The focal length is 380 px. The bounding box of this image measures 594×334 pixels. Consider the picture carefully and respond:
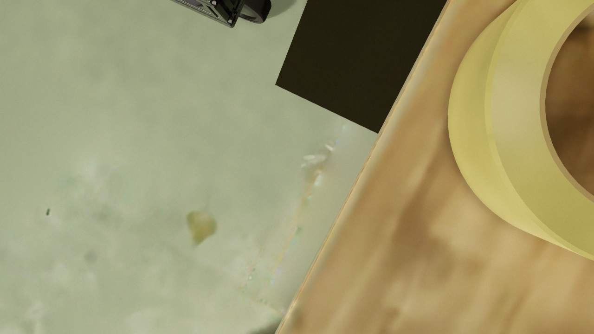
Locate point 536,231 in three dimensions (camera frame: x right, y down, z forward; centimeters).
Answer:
(8.8, 2.4, 14.0)

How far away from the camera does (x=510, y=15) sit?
129 millimetres

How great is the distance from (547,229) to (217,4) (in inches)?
22.99

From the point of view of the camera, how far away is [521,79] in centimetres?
12.6

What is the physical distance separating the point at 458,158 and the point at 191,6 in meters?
0.629

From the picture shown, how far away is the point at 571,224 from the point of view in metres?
0.126

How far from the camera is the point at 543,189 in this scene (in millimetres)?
127

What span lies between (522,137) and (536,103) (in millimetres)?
12

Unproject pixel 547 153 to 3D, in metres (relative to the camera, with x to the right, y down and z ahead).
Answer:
(0.083, -0.005, 0.126)

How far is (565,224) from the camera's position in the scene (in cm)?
12.6

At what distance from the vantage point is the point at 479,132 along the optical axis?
0.137 m

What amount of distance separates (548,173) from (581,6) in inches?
2.16

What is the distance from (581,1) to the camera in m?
0.123

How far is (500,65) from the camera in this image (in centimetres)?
12.7

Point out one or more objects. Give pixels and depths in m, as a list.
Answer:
- yellow tape roll [491,86]: 0.128 m
